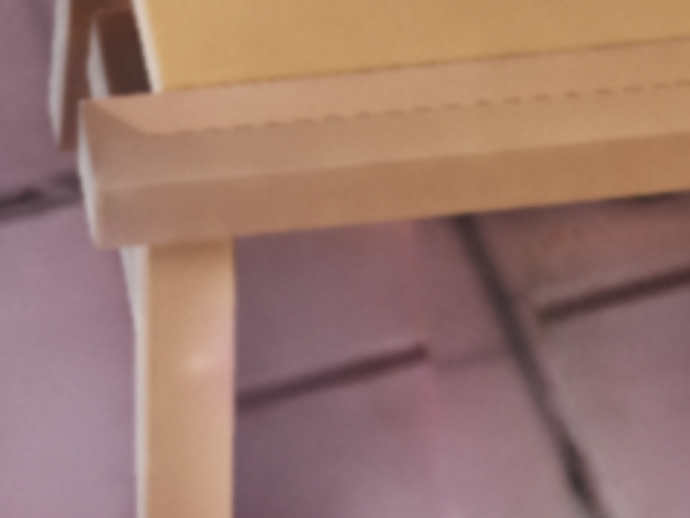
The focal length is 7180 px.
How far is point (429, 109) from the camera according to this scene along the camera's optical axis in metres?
2.066

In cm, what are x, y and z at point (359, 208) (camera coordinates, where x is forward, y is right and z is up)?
(206.6, 0.4, 1.5)

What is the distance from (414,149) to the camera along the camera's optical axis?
2.055 meters

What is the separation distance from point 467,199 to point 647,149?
0.054 metres

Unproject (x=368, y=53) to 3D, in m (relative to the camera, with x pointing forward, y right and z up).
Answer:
(2.079, 0.007, 0.059)

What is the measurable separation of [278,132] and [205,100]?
2.4cm

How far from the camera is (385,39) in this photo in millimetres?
2083

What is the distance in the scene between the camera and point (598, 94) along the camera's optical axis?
2072 millimetres

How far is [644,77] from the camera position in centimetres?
207.7

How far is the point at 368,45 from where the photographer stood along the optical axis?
208.2 cm

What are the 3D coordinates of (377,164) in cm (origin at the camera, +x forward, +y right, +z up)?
(205.3, 0.9, 2.7)

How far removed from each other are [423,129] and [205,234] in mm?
70

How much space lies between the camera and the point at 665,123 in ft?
6.776

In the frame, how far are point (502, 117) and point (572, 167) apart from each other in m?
0.025

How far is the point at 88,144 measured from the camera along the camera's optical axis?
6.737ft

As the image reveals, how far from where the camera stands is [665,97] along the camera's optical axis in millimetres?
2072

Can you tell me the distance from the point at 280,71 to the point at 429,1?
0.170 ft
